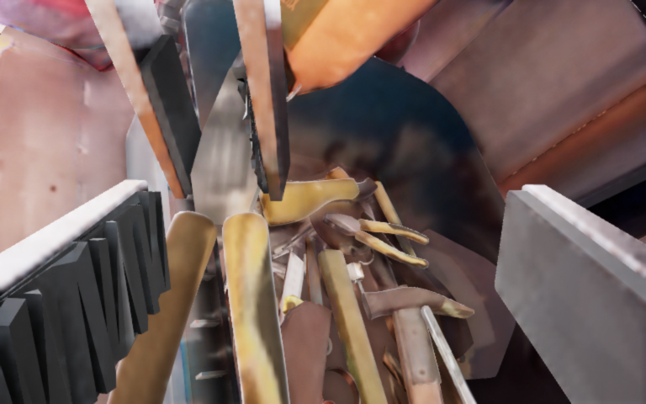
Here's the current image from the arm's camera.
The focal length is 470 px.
**Any idea how far the surface at 20,152 is from the yellow tool handle at 307,203?**
10.1 inches

**Say how far the surface at 373,245 is from the long yellow strip at 365,372.**
5.7 inches

**Depth to the surface at 373,245, please.**
20.7 inches

**What's the camera's distance to the long yellow strip at 365,372?**
17.0 inches

**The surface at 194,221 is how far from the surface at 286,224?**
14.0 inches

